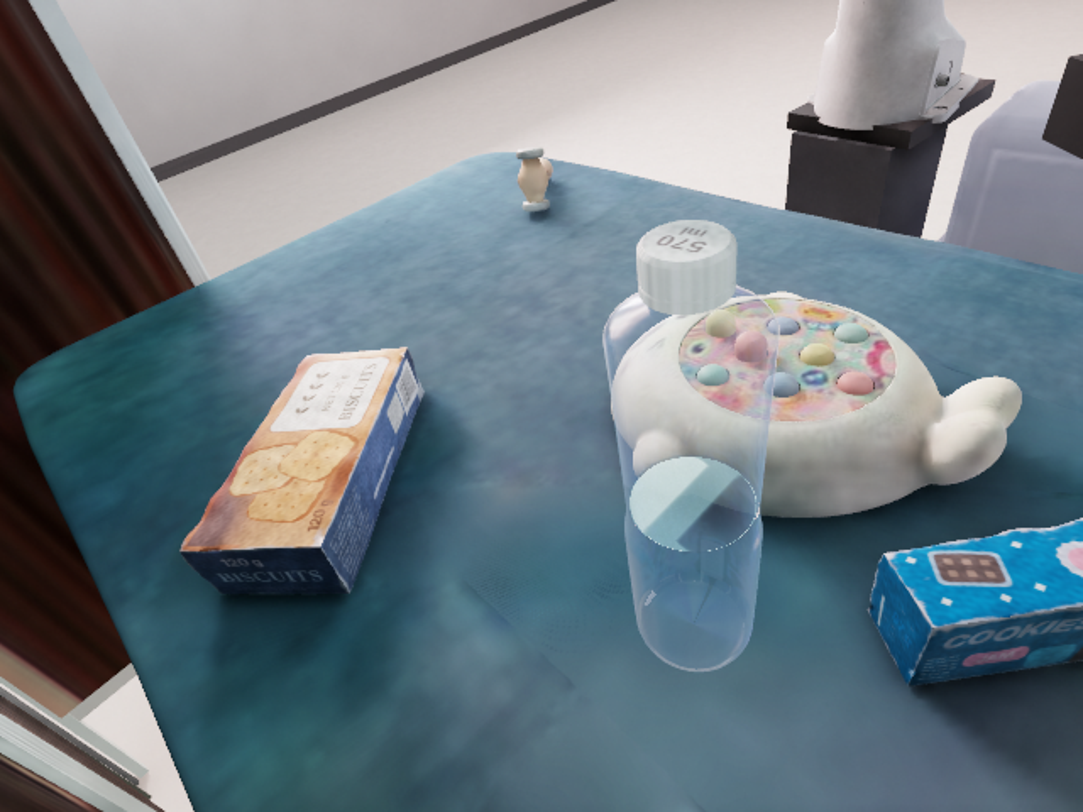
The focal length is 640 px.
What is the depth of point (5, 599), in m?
0.812
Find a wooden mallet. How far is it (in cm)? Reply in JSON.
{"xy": [538, 171], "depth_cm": 77.5}
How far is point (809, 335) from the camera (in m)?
0.456
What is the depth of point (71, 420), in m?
0.620
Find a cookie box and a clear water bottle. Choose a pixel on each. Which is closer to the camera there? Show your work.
Cookie box: pixel (1033, 598), depth ≈ 28.4 cm
Clear water bottle: pixel (682, 427), depth ≈ 22.0 cm
Depths: 22.0 < 28.4
Closer: clear water bottle
